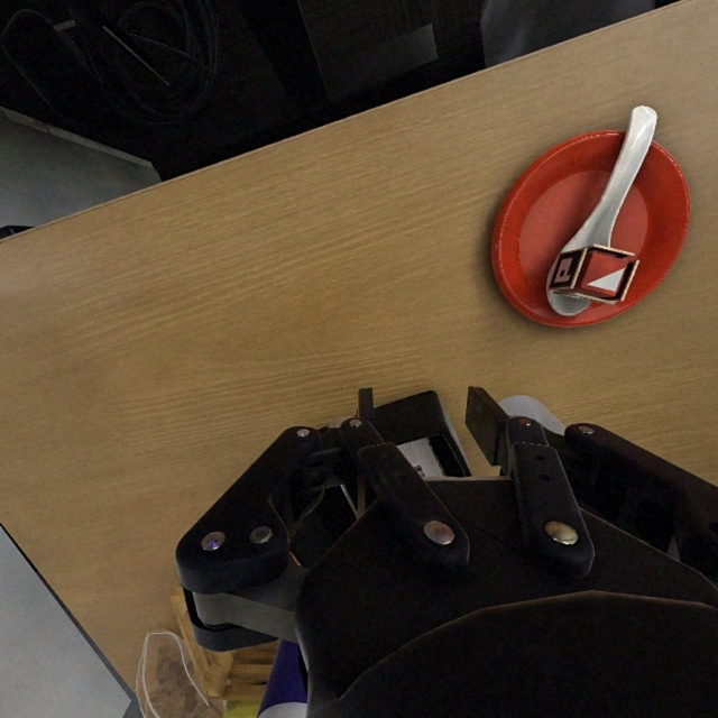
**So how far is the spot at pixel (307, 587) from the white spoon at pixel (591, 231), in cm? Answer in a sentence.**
The 3D distance between the spot at pixel (307, 587) and the white spoon at pixel (591, 231) comes to 28.9 centimetres.

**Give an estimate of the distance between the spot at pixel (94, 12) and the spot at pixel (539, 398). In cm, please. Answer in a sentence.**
The 3D distance between the spot at pixel (94, 12) and the spot at pixel (539, 398) comes to 52.8 centimetres.

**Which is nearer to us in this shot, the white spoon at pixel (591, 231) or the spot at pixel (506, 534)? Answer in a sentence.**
Of the white spoon at pixel (591, 231) and the spot at pixel (506, 534), the camera is closer to the spot at pixel (506, 534).

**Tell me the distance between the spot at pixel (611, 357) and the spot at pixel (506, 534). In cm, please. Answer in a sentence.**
The spot at pixel (506, 534) lies at a distance from the spot at pixel (611, 357) of about 28.1 centimetres.

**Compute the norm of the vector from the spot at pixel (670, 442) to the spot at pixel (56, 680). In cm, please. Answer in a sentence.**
Going straight from the spot at pixel (670, 442) to the spot at pixel (56, 680) covers 82.5 centimetres.

